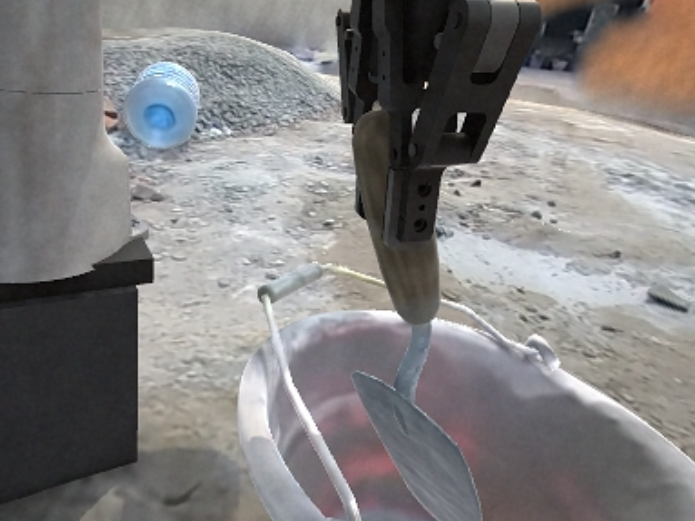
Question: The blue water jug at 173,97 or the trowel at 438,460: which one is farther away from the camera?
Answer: blue water jug

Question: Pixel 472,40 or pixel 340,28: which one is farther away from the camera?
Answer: pixel 340,28

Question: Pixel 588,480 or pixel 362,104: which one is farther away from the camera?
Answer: pixel 588,480

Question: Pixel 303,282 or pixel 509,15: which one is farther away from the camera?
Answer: pixel 303,282

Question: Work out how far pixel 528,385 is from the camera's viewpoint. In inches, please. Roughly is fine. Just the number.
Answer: 17

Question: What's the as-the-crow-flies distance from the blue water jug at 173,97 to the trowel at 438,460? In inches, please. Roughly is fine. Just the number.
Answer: 66

